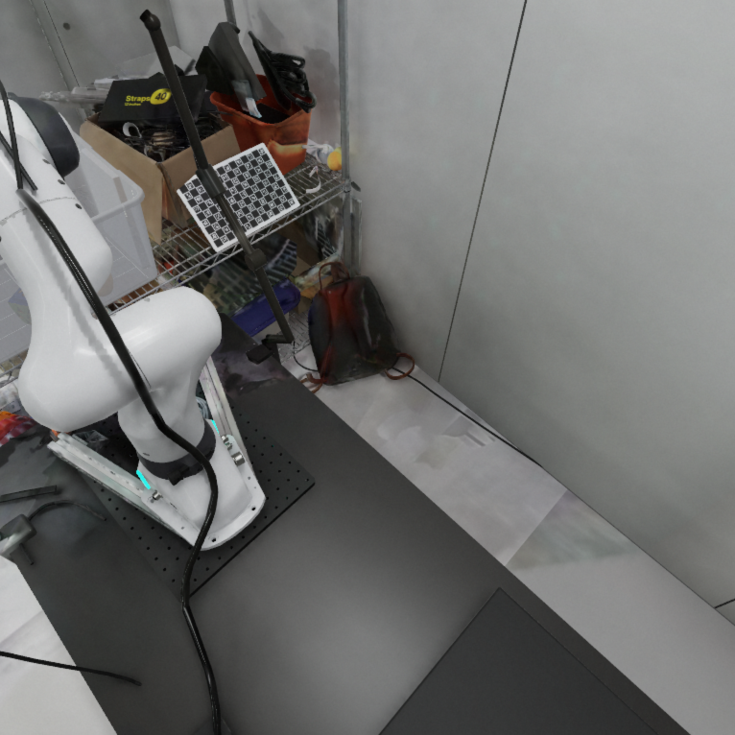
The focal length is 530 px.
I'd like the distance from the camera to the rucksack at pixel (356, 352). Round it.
1.9 meters

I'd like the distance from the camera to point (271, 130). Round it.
1.5 meters

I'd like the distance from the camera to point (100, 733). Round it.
1.4 meters

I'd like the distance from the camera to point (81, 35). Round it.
1.9 meters

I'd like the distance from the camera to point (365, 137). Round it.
1.6 meters

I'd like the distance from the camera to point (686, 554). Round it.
1.6 meters

